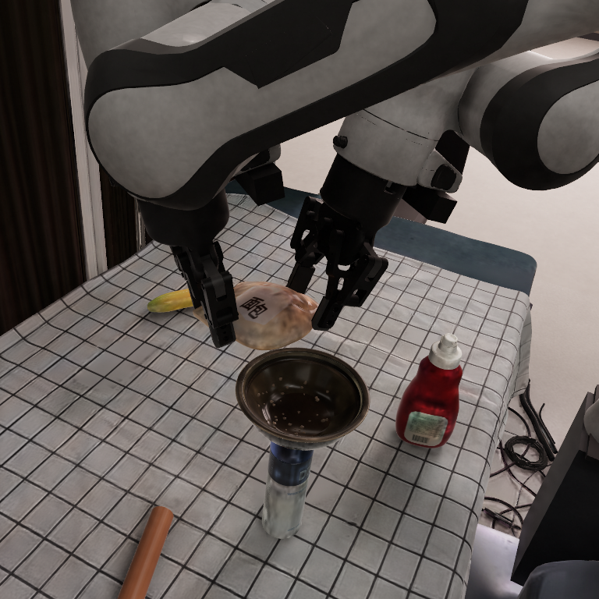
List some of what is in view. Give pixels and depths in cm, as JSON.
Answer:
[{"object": "tall cylindrical bottle", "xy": [288, 522], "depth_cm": 70.9}, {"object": "reddish-brown rod", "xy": [143, 577], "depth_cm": 64.6}, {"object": "yellow banana", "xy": [166, 300], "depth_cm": 103.4}, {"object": "red bottle", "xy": [436, 394], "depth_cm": 80.4}, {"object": "metal bowl", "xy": [329, 388], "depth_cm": 66.8}]

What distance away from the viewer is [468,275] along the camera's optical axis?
1257 millimetres

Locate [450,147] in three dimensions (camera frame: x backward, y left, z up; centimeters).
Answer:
(-213.4, -50.9, 51.2)

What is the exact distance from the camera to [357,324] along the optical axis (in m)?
1.084

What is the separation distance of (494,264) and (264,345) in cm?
82.3

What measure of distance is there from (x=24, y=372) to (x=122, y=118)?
2.180 feet

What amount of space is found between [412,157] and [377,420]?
17.59 inches

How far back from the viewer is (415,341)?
106.0 cm

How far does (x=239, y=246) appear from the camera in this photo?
124.9 centimetres

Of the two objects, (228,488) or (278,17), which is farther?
(228,488)

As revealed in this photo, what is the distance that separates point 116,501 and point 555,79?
634 millimetres

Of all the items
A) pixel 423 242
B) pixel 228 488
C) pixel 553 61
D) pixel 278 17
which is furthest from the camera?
pixel 423 242

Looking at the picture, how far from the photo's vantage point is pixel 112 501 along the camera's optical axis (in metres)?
0.745

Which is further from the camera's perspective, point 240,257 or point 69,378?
point 240,257

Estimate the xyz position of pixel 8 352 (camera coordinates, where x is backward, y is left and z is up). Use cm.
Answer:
(-93.0, 42.7, -7.9)

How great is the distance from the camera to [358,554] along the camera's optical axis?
2.360ft

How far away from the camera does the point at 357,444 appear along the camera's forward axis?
2.808ft

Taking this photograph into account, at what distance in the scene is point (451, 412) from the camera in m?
0.819
